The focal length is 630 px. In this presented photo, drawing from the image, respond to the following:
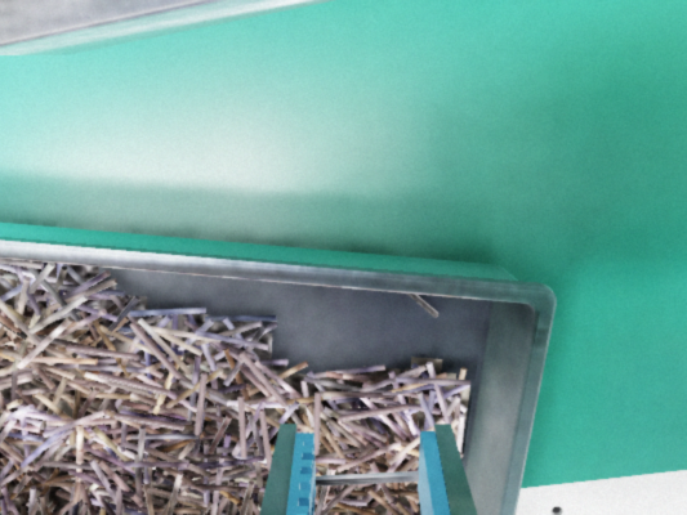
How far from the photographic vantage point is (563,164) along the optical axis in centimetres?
20.0

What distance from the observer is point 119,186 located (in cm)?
21.0

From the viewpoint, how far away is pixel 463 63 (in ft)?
0.630

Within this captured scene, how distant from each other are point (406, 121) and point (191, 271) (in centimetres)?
8.2

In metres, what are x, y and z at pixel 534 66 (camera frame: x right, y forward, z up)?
(0.059, 0.191, 0.059)

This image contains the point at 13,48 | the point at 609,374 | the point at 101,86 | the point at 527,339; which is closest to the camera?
the point at 13,48

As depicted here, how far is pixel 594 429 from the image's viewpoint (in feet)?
0.752

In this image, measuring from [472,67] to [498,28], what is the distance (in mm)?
13

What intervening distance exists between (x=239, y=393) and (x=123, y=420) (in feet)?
0.140

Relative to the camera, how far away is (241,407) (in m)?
0.218

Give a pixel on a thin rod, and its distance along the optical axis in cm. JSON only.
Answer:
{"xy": [382, 478], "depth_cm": 13.6}

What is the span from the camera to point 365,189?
206mm

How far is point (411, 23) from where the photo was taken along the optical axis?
0.189 meters

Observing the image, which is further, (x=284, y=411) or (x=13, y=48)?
(x=284, y=411)

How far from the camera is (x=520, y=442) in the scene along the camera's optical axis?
7.29 inches

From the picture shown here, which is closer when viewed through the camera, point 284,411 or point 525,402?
point 525,402

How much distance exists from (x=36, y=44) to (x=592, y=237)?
0.565 feet

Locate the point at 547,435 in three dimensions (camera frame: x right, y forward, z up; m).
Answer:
(0.076, 0.231, -0.066)
